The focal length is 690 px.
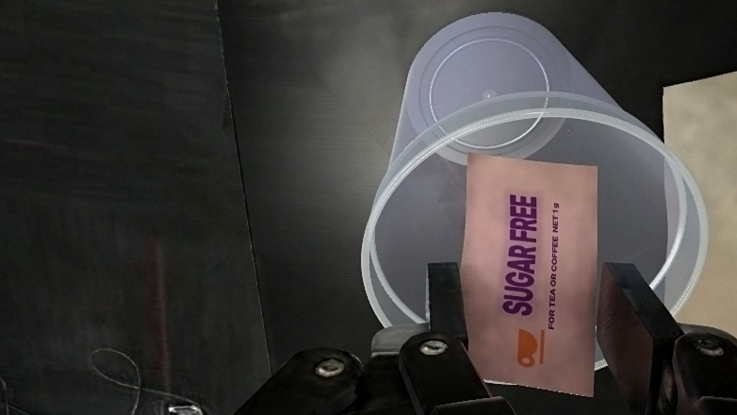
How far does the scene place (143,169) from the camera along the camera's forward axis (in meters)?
1.479

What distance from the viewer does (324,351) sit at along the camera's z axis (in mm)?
125

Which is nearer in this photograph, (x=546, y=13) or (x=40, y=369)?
(x=546, y=13)

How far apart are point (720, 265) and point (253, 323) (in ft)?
4.858

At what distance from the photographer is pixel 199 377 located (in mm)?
1823

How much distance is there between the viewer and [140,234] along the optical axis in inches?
61.99

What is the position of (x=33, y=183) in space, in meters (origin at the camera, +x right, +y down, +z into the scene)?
(-0.711, -0.051, 1.514)

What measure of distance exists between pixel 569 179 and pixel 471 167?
27mm

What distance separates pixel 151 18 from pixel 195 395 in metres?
1.018

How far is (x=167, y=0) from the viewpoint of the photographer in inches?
50.21

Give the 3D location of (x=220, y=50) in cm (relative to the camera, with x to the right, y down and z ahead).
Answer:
(-27.9, -29.6, 132.2)

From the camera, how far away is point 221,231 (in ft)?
5.112

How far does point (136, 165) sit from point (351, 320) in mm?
1232

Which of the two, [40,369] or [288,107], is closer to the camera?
[288,107]

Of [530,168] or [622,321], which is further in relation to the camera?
[530,168]

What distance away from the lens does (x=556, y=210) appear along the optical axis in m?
0.181

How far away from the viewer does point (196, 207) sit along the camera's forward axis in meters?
1.527
